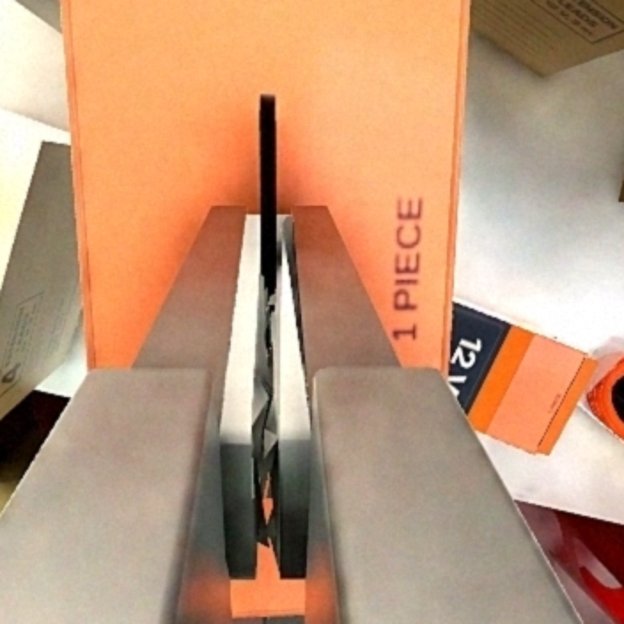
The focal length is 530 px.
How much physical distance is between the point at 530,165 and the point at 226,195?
0.531 meters

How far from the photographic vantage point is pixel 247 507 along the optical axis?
1.39 inches

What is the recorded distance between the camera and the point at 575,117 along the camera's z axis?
0.528 m

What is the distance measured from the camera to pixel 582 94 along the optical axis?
523 millimetres

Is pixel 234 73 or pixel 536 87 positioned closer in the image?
pixel 234 73

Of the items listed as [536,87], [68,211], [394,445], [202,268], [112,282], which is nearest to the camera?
[394,445]

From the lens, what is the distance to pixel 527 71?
1.682 ft

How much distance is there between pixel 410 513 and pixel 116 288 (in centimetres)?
5.9

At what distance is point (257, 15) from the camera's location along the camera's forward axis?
66 millimetres

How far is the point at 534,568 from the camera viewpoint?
21 mm

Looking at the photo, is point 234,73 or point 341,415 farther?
point 234,73

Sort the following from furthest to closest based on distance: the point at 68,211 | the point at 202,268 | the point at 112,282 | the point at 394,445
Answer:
the point at 68,211, the point at 112,282, the point at 202,268, the point at 394,445

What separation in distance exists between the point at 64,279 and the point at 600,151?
0.516 metres

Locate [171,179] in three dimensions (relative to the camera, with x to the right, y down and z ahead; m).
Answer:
(-0.019, -0.018, 0.069)

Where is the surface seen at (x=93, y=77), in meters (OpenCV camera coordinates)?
(-0.028, -0.030, 0.065)

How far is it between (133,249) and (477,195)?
0.513 metres

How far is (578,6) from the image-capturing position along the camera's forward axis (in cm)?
38.2

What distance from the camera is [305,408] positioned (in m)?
0.035

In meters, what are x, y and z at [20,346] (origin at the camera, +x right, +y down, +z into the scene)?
(-0.225, 0.027, 0.395)

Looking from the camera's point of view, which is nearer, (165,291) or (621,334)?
(165,291)

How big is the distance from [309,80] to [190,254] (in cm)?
3.1

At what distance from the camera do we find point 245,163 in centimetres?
7.0

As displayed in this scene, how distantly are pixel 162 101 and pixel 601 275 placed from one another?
59.3 centimetres
